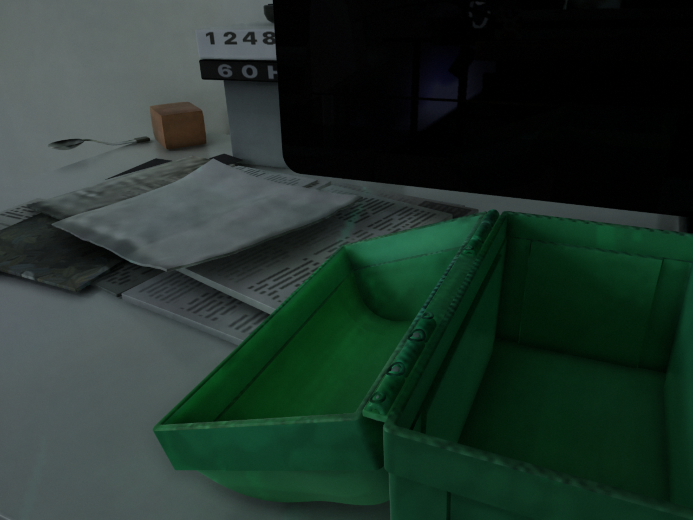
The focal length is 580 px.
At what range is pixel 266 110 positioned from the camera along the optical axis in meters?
0.500

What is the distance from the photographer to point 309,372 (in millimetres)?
232

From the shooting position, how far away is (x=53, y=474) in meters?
0.202

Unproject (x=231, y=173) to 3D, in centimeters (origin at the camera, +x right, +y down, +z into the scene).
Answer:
(-8.7, -6.6, 44.0)

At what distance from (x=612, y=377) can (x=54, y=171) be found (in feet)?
1.644

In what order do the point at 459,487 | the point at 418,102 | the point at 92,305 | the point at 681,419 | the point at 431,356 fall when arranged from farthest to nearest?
1. the point at 418,102
2. the point at 92,305
3. the point at 681,419
4. the point at 431,356
5. the point at 459,487

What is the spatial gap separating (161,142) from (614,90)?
451mm

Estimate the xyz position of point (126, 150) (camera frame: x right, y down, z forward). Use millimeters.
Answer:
(-226, -113, 597)

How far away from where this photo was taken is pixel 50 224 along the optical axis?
404 millimetres

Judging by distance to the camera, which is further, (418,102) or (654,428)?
(418,102)

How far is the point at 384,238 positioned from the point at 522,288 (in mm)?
66

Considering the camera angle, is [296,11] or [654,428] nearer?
[654,428]

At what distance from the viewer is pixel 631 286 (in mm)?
228

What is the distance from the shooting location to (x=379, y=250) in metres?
0.274

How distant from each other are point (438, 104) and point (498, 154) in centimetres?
4.4

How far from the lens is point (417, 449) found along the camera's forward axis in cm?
12.7

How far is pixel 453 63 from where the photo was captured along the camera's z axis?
31.8 cm
